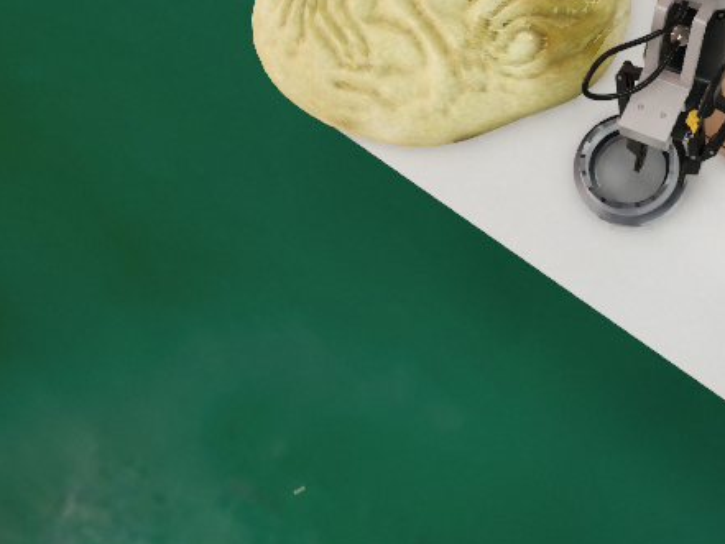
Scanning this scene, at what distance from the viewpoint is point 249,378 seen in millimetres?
2181

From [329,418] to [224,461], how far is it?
0.200 meters

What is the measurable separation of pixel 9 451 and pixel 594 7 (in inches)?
56.23

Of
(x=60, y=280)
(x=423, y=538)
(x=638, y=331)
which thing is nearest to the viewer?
(x=638, y=331)

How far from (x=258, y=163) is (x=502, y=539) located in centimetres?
75.5

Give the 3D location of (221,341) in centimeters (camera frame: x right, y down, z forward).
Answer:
(-24.2, 11.8, 220.1)

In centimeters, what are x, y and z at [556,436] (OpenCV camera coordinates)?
(31.0, 26.2, 202.6)

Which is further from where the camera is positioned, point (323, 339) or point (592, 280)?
point (323, 339)

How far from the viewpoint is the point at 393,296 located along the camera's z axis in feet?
6.957

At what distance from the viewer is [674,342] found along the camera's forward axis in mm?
1310

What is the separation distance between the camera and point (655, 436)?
198.3cm

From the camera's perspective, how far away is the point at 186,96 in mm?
2257

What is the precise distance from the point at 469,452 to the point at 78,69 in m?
0.989

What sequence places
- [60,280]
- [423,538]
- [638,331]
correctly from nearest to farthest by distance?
[638,331] → [423,538] → [60,280]

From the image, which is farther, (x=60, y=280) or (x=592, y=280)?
(x=60, y=280)

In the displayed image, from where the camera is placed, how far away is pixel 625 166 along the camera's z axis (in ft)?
4.390

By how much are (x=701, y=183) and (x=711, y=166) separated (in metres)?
0.020

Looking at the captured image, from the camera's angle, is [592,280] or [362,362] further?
[362,362]

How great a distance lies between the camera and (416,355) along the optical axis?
6.894ft

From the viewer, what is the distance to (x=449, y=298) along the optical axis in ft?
6.868

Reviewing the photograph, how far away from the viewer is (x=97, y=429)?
2.252 m

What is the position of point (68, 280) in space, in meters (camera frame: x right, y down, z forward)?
(-0.524, 0.014, 2.292)

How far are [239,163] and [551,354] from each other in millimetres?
636
